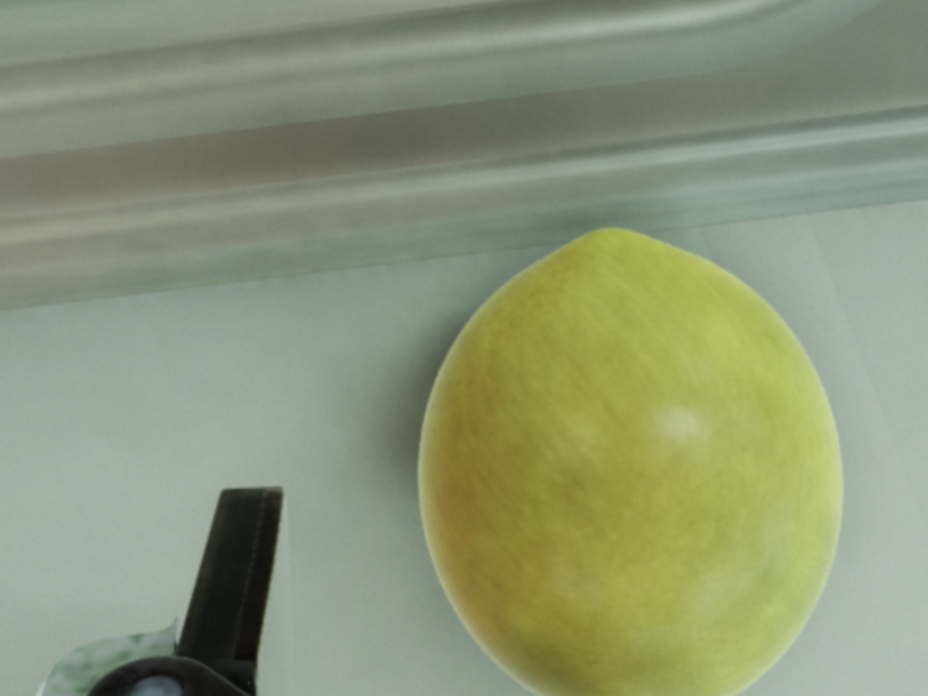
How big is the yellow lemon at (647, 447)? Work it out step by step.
Real span ≈ 6.0 cm
Edges: (527, 688), (733, 276)
Span in pixels = √((733 - 527)² + (688 - 276)²) = 461 px
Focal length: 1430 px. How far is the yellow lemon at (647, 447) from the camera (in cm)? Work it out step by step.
Depth = focal length · real span / span in pixels = 1430 · 6.0 / 461 = 18.6 cm
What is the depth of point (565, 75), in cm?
20.8
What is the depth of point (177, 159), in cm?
20.9
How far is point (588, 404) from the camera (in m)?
0.17
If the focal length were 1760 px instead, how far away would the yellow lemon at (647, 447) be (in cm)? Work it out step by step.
Depth = focal length · real span / span in pixels = 1760 · 6.0 / 461 = 22.9 cm
